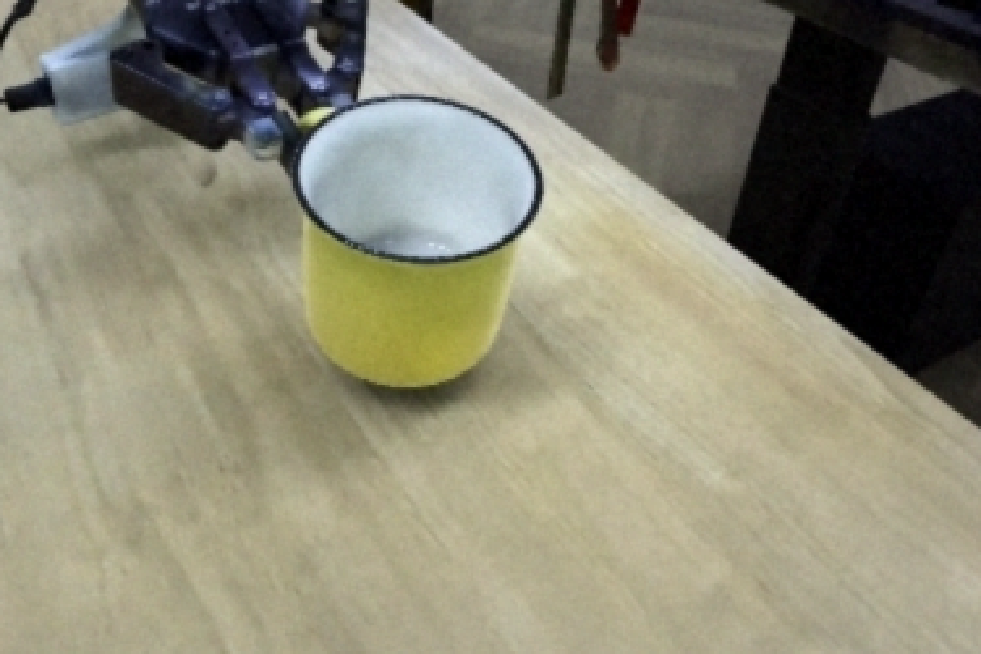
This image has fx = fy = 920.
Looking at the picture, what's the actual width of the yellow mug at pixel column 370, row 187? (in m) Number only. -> 0.088
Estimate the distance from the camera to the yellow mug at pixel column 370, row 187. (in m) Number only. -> 0.405
